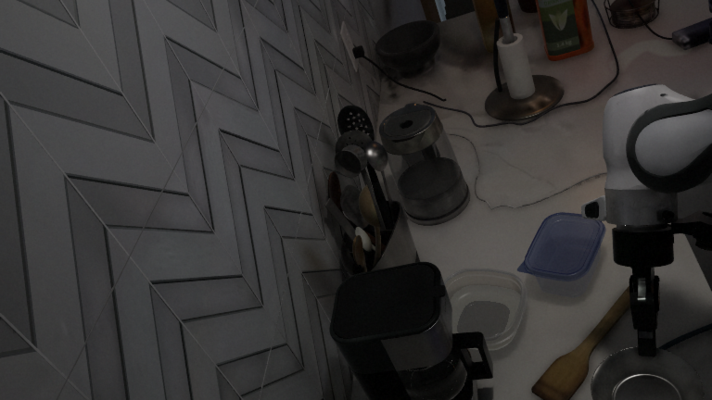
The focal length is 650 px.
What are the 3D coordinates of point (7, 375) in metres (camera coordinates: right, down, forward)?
(-0.265, 0.134, 0.491)

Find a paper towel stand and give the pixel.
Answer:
(538, 90)

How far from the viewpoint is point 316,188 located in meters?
1.252

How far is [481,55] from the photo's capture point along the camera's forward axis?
197.7 cm

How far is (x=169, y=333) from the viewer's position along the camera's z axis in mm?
698

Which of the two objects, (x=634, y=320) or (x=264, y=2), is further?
(x=264, y=2)

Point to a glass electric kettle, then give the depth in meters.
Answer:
(431, 176), 1.378 meters

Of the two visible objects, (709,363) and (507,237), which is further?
(507,237)

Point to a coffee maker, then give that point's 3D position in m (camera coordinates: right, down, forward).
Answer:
[387, 309], at (0.046, 0.162, 0.951)

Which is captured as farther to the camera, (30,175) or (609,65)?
(609,65)

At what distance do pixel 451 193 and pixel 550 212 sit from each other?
0.697ft

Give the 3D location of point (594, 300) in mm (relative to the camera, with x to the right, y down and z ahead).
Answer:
(423, 178, 1144)

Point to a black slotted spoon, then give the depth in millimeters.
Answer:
(369,130), 1342 millimeters

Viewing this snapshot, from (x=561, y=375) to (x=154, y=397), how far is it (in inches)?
26.53

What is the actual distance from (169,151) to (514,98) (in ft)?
3.717

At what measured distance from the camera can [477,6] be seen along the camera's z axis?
1.875 metres

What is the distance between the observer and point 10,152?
544 millimetres

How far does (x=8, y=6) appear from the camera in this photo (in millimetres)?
579

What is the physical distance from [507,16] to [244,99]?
81.9 cm

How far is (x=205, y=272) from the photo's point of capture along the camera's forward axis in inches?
31.23

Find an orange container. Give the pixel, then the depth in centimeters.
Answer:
(562,33), 174.4 centimeters

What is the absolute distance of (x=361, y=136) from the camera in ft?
4.395

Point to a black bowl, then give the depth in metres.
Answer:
(420, 40), 2.050 metres
